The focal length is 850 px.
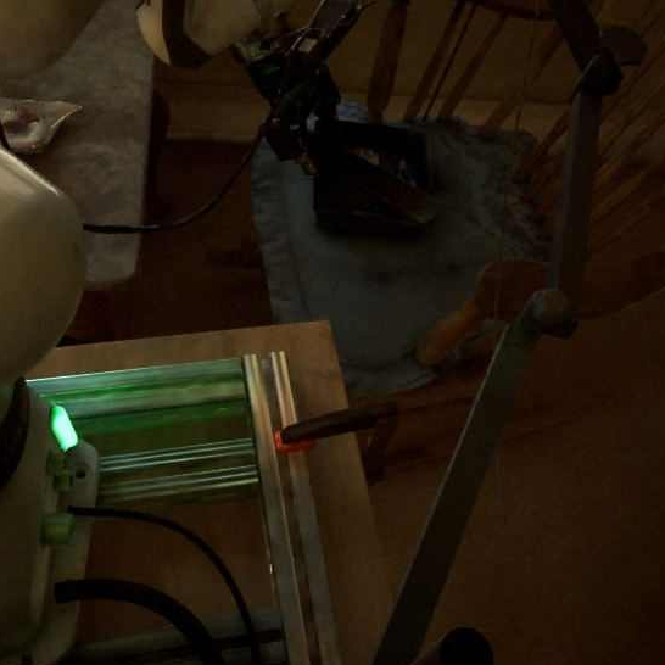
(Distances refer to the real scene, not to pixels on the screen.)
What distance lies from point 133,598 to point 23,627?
0.071 meters

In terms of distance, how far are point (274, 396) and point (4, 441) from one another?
25.9 cm

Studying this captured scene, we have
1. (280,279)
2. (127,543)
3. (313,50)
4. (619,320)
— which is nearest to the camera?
(127,543)

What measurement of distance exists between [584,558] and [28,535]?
116.5cm

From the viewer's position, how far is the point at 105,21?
3.889 feet

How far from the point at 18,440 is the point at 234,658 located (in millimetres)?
221

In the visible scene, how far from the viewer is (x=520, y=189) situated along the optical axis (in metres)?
1.289

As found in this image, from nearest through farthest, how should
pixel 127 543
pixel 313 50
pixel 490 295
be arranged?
pixel 127 543, pixel 490 295, pixel 313 50

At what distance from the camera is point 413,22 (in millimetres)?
1607

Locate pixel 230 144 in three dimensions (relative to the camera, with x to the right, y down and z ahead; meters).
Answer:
(-0.222, -0.411, 1.856)

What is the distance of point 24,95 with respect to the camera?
1.099 metres

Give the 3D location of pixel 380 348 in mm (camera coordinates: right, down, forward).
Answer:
(63, 21, 1108)

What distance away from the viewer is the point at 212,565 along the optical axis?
0.682 meters

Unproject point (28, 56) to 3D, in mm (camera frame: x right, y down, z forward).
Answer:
(-141, -128, 395)

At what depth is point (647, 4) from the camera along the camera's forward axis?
1549 mm

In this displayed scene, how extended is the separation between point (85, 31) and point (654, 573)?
1275 millimetres

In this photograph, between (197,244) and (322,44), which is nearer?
(322,44)

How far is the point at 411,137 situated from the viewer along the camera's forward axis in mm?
1232

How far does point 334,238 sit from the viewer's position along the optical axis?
1182mm

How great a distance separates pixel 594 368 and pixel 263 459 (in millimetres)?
1158

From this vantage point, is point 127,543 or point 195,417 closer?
point 127,543

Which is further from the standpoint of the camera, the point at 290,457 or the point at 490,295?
the point at 490,295

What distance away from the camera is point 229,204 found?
1.775m
